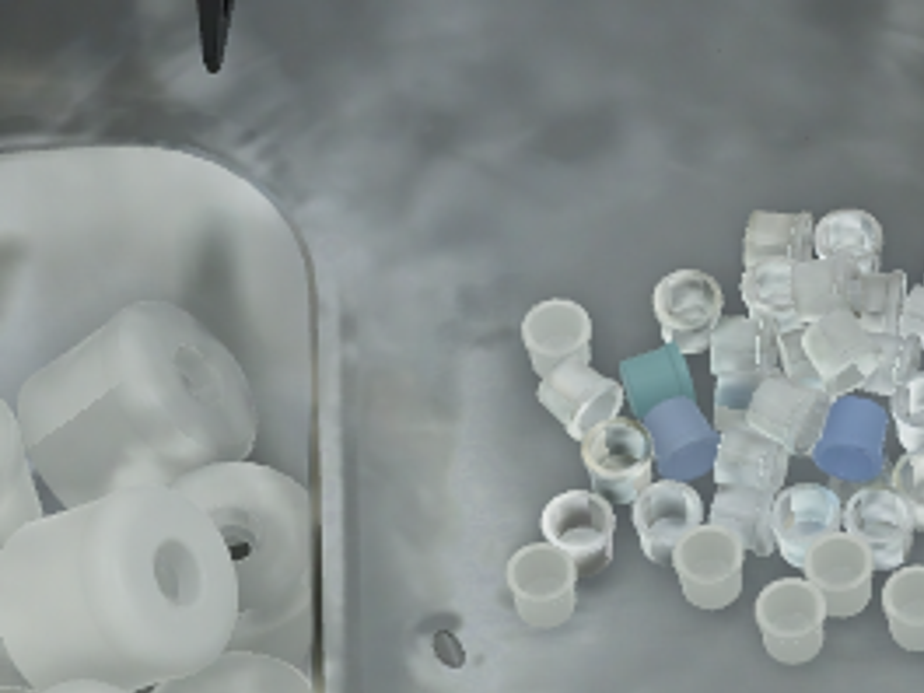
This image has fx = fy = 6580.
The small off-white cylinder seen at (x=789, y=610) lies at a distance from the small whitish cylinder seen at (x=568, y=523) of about 0.2 ft.
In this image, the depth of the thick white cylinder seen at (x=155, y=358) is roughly 6.5 ft.
